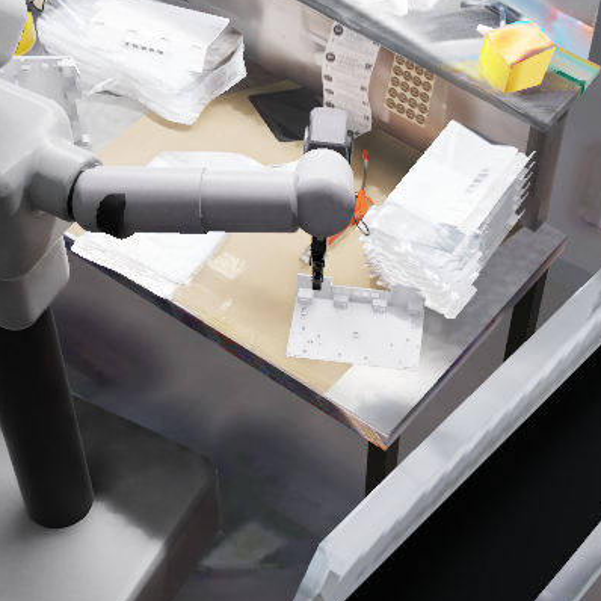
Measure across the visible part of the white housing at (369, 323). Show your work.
Physical span ≈ 22.0 cm
Endpoints: (293, 315), (422, 329)
Span in the image = √((422 − 293)² + (329 − 315)²) = 130 px
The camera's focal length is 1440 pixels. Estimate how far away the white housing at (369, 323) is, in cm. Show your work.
Depth = focal length × physical span ÷ span in the image = 1440 × 22.0 ÷ 130 = 243.7 cm
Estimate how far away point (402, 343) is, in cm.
241.2
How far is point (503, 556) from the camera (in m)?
1.80
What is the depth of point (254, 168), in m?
2.61
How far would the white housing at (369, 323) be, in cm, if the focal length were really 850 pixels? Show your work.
Depth = focal length × physical span ÷ span in the image = 850 × 22.0 ÷ 130 = 143.8 cm
